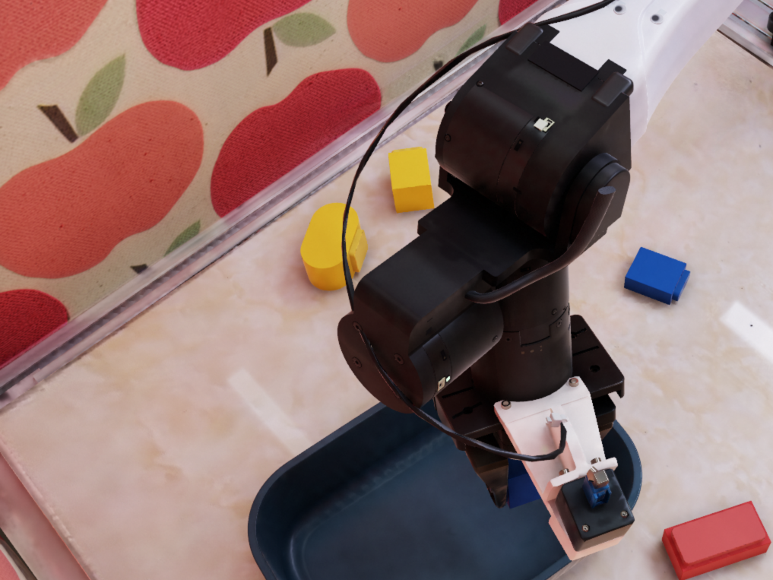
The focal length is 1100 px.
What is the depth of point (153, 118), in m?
0.85
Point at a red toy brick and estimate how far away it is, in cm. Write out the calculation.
Position in the image: (738, 528)
Opposite edges: (668, 556), (763, 525)
Apparent size = √((763 - 668)² + (556 - 525)²) = 100 px
Actual size ≈ 6.6 cm
Distance = focal length · actual size / apparent size = 1100 · 6.6 / 100 = 72.6 cm
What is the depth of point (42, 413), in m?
0.83
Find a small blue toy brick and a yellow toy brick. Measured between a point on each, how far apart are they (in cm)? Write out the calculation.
Small blue toy brick: pixel (654, 272), depth ≈ 85.4 cm
Yellow toy brick: pixel (401, 164), depth ≈ 90.0 cm
Offset across the image ≈ 22.0 cm
Depth offset = 90.0 - 85.4 = 4.6 cm
Distance = √(offset across the image² + depth offset²) = √(22.0² + 4.6²) = 22.5 cm
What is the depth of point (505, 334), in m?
0.57
